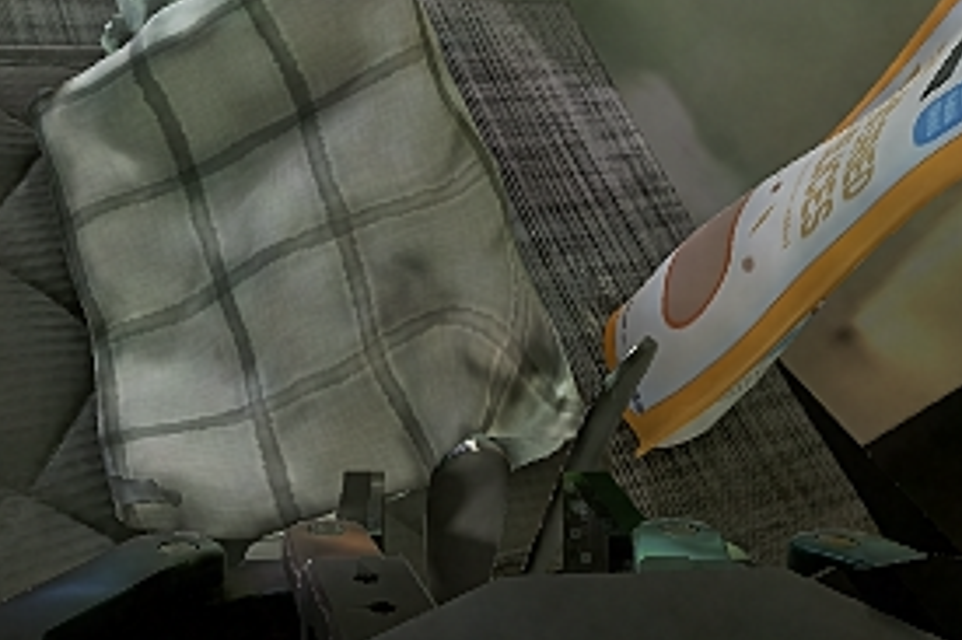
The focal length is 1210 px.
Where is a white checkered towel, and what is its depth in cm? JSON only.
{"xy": [264, 201], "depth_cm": 32.6}
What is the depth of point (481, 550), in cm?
19.9
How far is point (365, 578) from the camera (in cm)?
12.9
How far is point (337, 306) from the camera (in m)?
0.314
